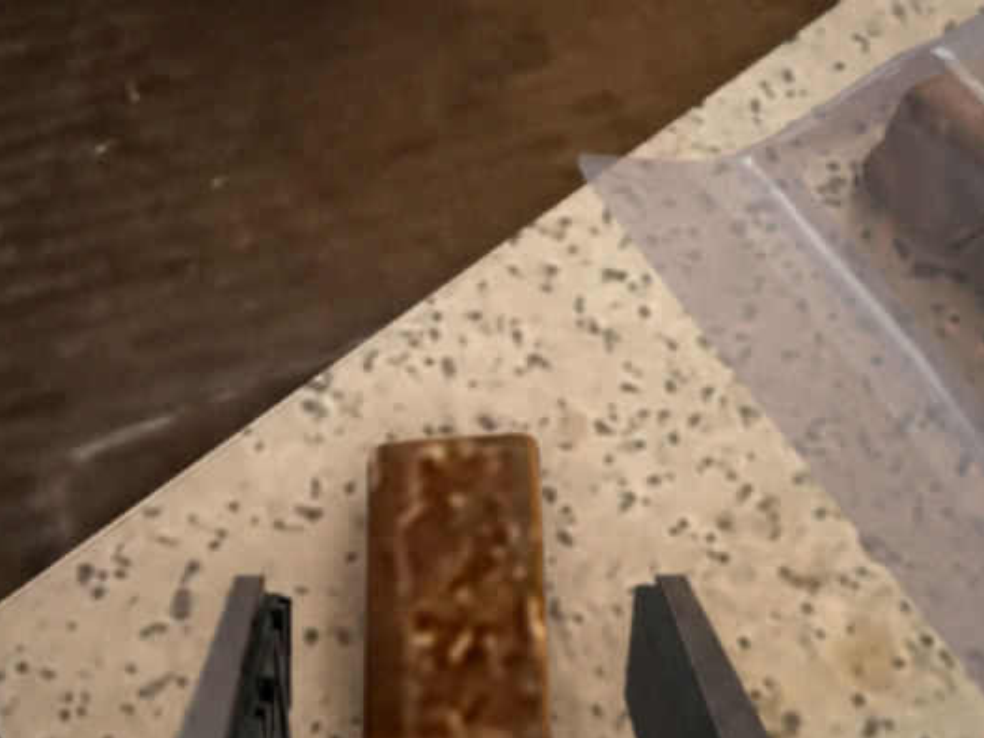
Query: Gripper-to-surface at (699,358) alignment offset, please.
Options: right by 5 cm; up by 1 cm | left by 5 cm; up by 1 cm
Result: right by 5 cm; up by 1 cm
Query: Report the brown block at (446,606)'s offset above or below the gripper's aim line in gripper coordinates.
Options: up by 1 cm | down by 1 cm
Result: down by 1 cm
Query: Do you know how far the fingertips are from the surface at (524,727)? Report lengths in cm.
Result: 3 cm
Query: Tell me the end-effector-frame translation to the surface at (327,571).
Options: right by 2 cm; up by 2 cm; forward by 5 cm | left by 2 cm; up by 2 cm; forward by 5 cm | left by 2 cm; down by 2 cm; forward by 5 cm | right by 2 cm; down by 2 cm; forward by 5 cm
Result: left by 2 cm; down by 2 cm; forward by 5 cm
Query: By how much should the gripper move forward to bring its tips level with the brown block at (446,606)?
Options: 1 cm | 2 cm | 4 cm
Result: 2 cm
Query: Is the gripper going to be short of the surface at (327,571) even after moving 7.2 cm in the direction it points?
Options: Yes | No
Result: No
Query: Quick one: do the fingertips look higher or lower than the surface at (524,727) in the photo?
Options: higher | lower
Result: higher
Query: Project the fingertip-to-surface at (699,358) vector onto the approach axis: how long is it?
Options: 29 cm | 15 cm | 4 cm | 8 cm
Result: 8 cm
